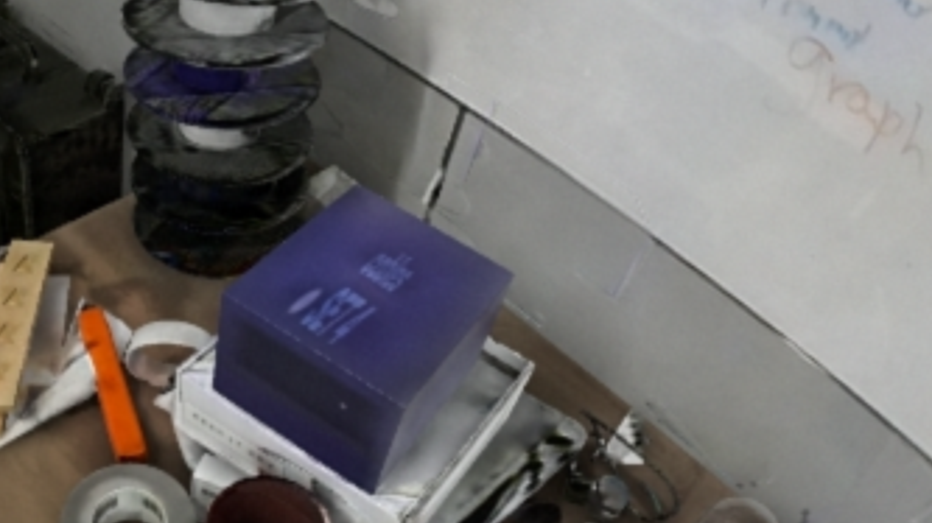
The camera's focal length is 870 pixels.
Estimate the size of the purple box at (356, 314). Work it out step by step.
Real span ≈ 19.9 cm
Endpoints: (278, 433), (419, 221)
Span in the image = √((419 - 278)² + (433 - 221)²) = 255 px
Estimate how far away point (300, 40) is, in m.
0.78
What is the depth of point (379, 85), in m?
0.99
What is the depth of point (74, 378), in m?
0.79
